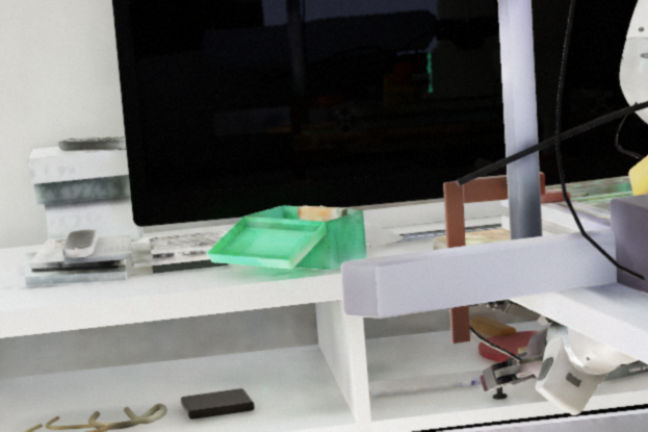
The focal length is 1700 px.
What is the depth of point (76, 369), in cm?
257.6
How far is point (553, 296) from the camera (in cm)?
143.6
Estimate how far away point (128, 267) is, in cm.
231.2
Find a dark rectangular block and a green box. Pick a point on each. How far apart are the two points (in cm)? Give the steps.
Dark rectangular block: at (196, 405), depth ≈ 228.6 cm
Green box: at (325, 244), depth ≈ 217.1 cm
Difference across the image ≈ 28.2 cm
Depth difference = 228.6 - 217.1 = 11.5 cm
Total distance = sqrt(difference across the image^2 + depth difference^2) = sqrt(28.2^2 + 11.5^2) = 30.5 cm
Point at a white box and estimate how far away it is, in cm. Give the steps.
Position in the image: (45, 168)
Opposite edges: (76, 151), (81, 200)
Size in the image = sqrt((81 - 76)^2 + (200 - 151)^2) = 49 px
Actual size ≈ 7.1 cm
Distance = focal length * actual size / size in the image = 1700 * 7.1 / 49 = 246.3 cm
